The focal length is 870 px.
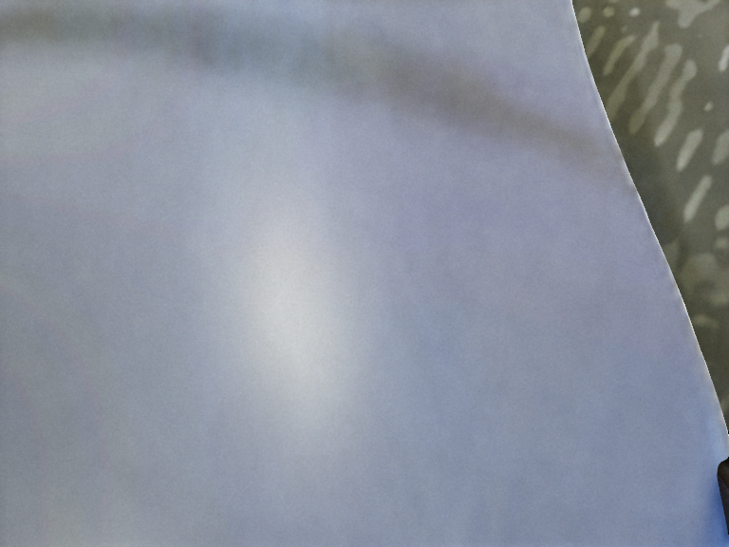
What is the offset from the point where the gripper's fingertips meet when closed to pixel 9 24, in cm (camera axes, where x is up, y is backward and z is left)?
(4.4, -0.1, 2.5)

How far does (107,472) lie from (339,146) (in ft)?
0.106

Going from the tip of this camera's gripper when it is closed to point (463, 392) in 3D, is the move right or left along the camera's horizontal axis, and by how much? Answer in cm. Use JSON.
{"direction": "right", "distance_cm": 1.6}

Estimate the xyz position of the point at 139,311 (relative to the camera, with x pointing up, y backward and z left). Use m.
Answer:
(-0.003, -0.066, 0.017)

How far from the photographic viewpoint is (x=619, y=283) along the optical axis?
0.073 m

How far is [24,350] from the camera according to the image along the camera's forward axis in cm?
6.6

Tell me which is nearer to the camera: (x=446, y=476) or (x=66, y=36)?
(x=446, y=476)

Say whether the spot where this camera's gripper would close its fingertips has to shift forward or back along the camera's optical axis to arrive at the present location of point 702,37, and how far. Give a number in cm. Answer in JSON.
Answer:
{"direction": "forward", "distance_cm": 5.9}

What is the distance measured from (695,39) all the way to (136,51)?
0.328 feet

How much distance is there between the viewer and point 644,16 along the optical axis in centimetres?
14.5

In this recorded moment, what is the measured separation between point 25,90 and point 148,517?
0.138 ft

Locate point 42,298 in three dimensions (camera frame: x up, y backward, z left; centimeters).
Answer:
(-0.2, -6.8, 2.5)

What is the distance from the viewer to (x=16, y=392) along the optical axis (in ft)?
0.211

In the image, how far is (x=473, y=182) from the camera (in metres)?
0.074

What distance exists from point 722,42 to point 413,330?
10.4 cm

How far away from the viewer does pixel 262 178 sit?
0.072 m

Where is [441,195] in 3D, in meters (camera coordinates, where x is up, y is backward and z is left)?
(0.007, -0.073, -0.007)

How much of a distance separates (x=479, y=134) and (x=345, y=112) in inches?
0.48

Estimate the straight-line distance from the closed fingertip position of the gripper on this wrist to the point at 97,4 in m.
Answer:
0.049

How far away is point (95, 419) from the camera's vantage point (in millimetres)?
62

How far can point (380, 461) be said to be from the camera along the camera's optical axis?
0.198 ft

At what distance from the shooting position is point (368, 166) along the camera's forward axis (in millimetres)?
73
